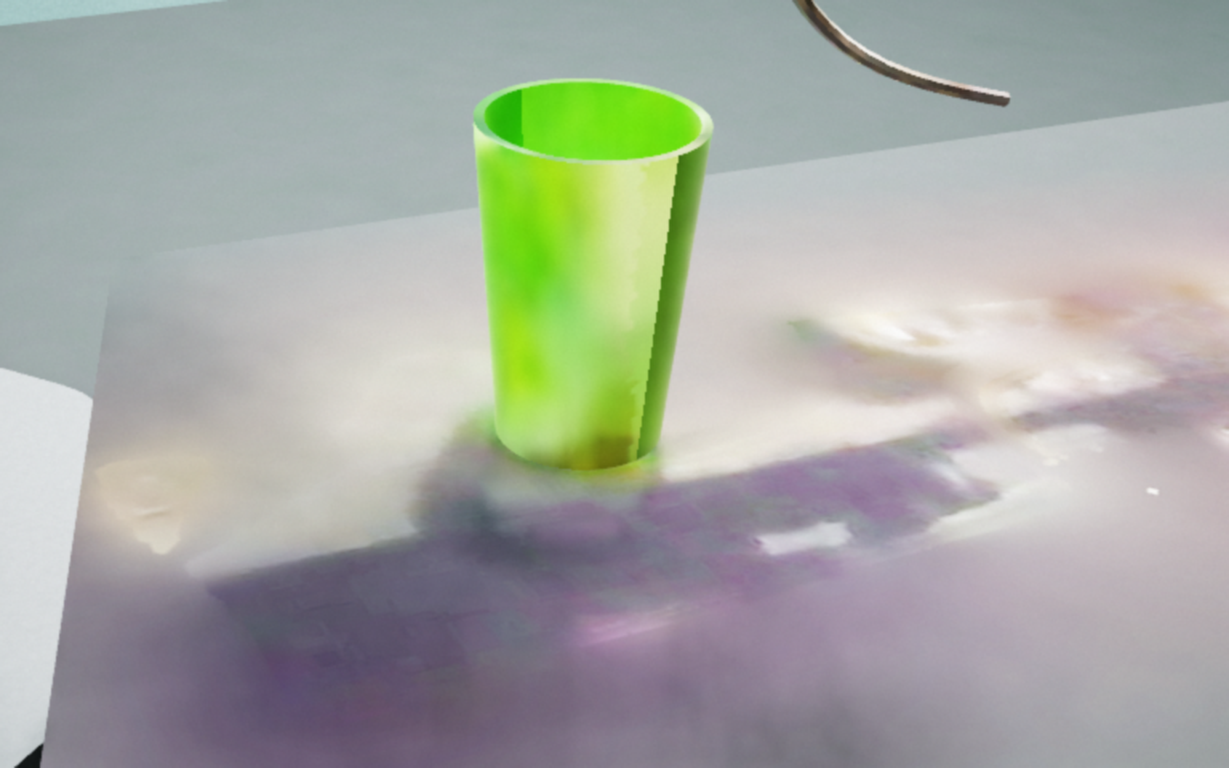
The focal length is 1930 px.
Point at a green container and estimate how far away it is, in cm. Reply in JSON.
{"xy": [607, 319], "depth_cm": 70.4}
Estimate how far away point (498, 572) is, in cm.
67.8
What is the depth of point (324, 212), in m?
1.561
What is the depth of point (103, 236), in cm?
150.0
